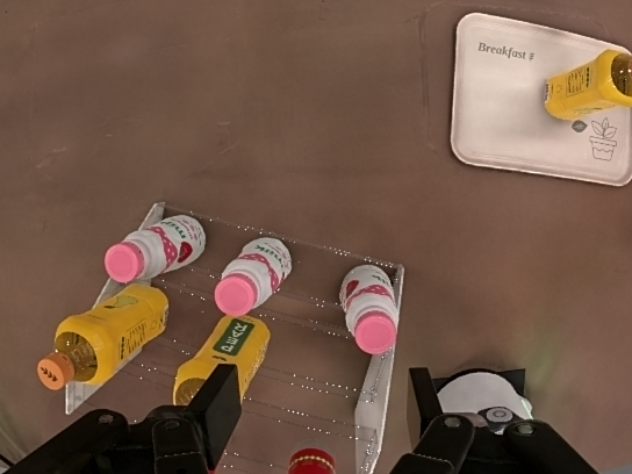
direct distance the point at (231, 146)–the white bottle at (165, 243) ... 7.3 inches
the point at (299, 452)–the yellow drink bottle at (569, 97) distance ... 20.9 inches
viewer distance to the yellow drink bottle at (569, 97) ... 19.2 inches
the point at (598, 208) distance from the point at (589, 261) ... 3.2 inches
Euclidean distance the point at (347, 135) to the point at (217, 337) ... 12.4 inches
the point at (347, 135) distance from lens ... 23.3 inches
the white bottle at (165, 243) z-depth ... 19.1 inches
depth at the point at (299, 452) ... 17.0 inches
